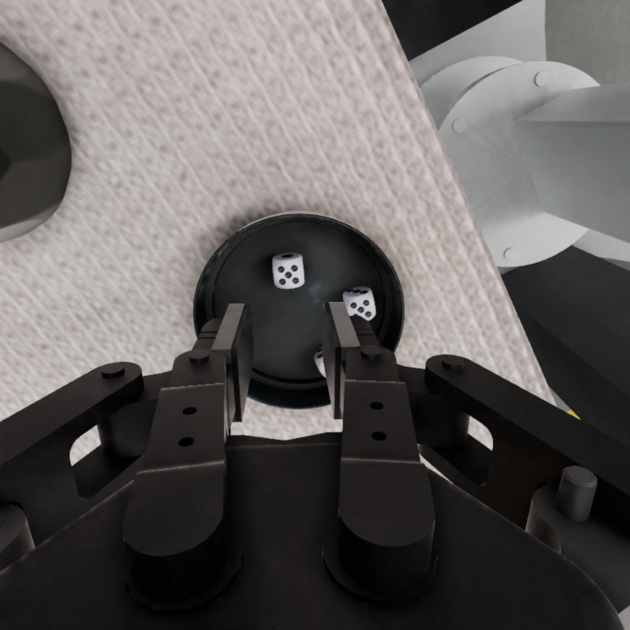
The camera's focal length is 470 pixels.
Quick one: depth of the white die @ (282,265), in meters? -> About 0.177 m.
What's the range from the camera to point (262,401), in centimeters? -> About 19.5 cm.
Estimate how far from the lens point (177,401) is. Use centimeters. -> About 8.7 cm.
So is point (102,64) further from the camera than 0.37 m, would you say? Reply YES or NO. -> NO.
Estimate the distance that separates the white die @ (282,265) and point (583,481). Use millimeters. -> About 125 mm.
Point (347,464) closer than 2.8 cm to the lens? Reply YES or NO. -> NO.
